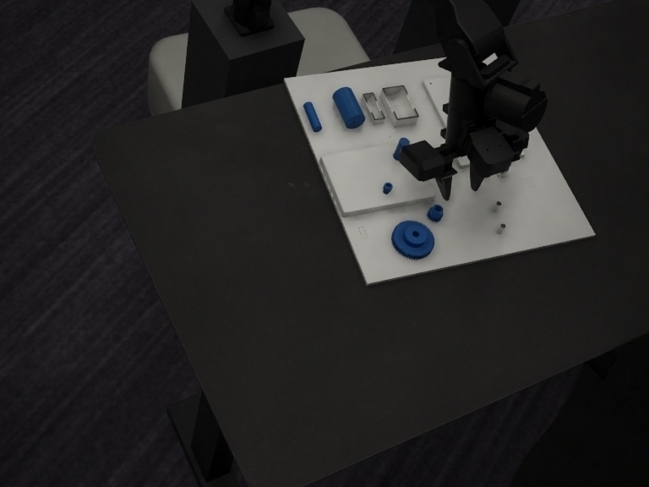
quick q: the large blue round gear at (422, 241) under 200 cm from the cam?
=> yes
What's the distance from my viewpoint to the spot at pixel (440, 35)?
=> 120 cm
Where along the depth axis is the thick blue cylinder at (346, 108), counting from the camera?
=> 142 cm
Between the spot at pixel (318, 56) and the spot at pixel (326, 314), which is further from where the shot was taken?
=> the spot at pixel (318, 56)
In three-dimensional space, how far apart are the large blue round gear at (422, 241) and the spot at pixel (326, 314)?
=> 18 cm
